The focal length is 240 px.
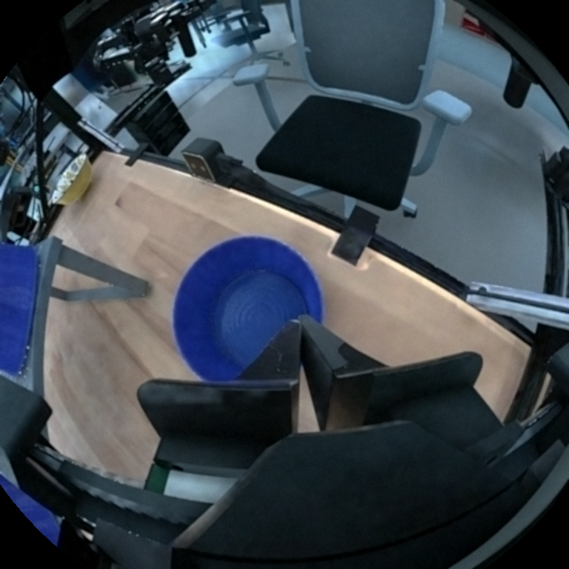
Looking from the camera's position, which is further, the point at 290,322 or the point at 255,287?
the point at 255,287

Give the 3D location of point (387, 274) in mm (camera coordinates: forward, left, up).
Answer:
(200, -92, 9)

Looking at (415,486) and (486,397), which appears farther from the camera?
(486,397)

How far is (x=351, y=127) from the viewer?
0.682 m

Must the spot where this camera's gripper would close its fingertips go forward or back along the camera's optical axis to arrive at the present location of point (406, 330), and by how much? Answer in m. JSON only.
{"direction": "forward", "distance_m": 0.074}

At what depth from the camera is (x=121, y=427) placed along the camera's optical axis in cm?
20.8

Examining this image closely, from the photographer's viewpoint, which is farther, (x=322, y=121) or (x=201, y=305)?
(x=322, y=121)

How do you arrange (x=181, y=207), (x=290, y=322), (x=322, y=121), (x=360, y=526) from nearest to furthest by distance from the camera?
1. (x=360, y=526)
2. (x=290, y=322)
3. (x=181, y=207)
4. (x=322, y=121)

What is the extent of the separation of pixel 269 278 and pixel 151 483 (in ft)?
0.634

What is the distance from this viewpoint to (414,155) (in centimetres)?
62.7

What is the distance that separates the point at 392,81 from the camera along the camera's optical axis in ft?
1.844

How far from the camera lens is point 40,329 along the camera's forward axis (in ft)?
0.346

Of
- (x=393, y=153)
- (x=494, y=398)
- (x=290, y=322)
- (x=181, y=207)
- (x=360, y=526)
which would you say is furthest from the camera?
(x=393, y=153)

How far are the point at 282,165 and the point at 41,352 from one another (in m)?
0.744

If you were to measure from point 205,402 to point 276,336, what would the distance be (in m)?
0.048

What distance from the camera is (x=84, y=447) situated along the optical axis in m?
0.208

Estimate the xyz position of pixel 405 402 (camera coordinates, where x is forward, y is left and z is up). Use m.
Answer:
(0.039, -0.024, -0.023)

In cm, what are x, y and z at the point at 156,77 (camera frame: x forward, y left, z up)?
(38.5, 32.6, 52.9)

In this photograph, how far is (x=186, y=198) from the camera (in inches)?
10.73

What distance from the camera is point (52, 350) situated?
0.266 m

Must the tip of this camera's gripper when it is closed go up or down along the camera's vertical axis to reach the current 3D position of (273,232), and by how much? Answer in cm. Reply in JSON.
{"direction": "up", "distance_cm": 7.2}

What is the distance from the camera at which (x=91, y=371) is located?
236mm

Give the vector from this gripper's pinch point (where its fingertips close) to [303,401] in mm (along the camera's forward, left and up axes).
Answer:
(75, -10, -79)

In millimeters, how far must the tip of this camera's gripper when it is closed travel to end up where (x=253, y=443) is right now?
74

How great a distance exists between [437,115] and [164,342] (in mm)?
688

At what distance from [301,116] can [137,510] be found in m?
0.985

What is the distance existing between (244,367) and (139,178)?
33.7 cm
